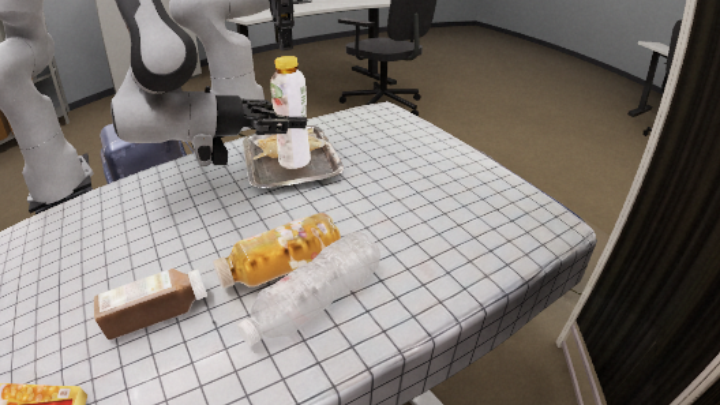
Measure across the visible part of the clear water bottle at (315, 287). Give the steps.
Physical size ≈ 6.0 cm
Endpoints: (301, 266), (327, 305)
Apparent size = √((327 - 301)² + (305 - 266)²) = 47 px
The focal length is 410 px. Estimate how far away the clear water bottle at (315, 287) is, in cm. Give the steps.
Distance from the camera = focal length × physical size / apparent size = 410 × 6.0 / 47 = 52.3 cm
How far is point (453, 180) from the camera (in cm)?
79.5
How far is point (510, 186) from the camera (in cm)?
78.4
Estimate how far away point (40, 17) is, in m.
0.565
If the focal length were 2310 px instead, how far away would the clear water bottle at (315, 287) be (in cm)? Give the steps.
Distance from the camera = focal length × physical size / apparent size = 2310 × 6.0 / 47 = 294.9 cm
